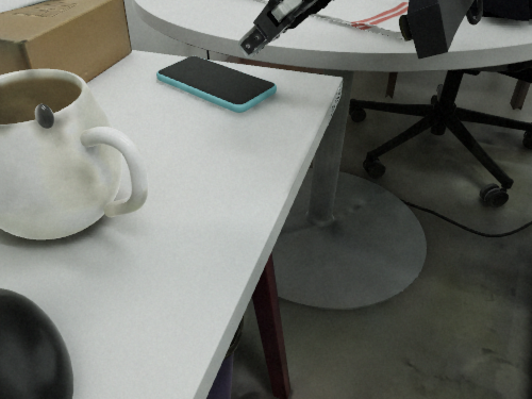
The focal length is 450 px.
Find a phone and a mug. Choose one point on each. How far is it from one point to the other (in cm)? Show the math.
Phone: pixel (215, 86), depth ≈ 51.0 cm
Mug: pixel (22, 167), depth ≈ 28.2 cm
Difference in the image plane ≈ 15.9 cm
Depth difference = 51.0 − 28.2 = 22.8 cm
Distance = √(difference in the image plane² + depth difference²) = √(15.9² + 22.8²) = 27.8 cm
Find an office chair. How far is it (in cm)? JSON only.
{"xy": [444, 106], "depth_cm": 159.5}
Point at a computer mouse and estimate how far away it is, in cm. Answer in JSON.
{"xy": [6, 361], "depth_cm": 21.9}
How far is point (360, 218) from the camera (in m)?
1.358
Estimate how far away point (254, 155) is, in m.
0.414
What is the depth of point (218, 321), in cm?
27.5
